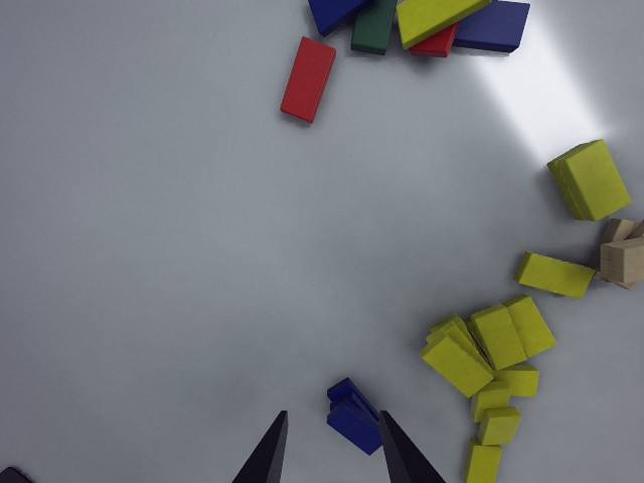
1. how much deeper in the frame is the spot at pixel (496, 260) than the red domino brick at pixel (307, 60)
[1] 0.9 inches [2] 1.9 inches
1
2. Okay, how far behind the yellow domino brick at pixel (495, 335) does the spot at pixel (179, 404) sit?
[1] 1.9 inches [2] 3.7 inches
1
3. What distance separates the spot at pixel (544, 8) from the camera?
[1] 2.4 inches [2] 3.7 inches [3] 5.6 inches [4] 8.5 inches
3
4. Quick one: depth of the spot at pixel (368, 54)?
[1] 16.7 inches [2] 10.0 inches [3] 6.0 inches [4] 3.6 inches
3
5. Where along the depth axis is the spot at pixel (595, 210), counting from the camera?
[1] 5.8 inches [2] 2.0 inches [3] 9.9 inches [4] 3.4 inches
1
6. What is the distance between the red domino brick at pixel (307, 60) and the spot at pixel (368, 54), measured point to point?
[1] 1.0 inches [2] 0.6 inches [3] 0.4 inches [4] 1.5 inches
4
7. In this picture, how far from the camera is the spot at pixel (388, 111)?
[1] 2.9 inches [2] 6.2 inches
2
